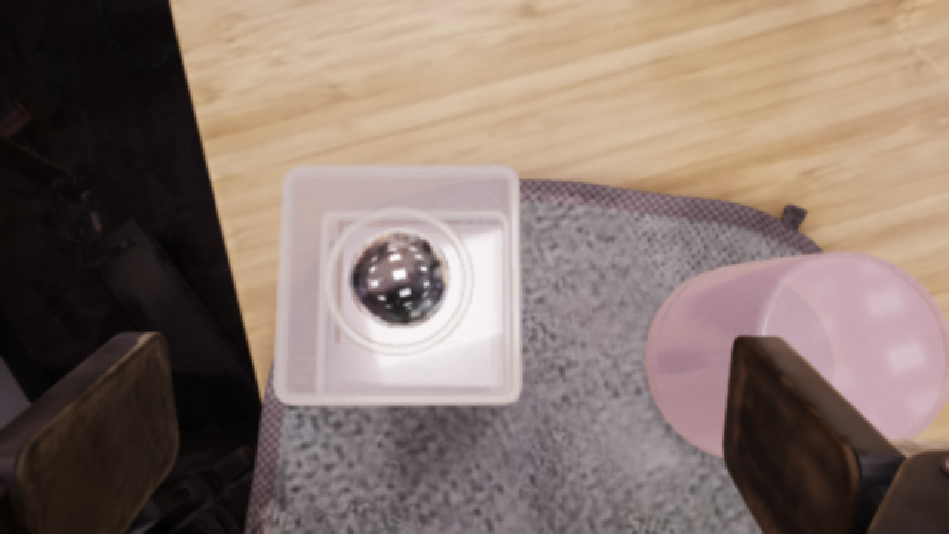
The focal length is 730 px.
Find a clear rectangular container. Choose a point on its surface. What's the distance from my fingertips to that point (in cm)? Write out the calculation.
Where the fingertips would meet: pixel (455, 362), depth ≈ 12.6 cm
Clear rectangular container: pixel (386, 312), depth ≈ 12.4 cm
Forward = object depth − fingertip depth = 12.4 − 12.6 = -0.2 cm
Right of the fingertips ≈ -1.2 cm
Down from the fingertips ≈ -0.9 cm
Distance = √(forward² + right² + down²) = √((-0.2)² + (-1.2)² + (-0.9)²) = 1.5 cm
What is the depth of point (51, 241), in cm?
103.9
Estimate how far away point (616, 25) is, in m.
0.31
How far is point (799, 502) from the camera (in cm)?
8.7
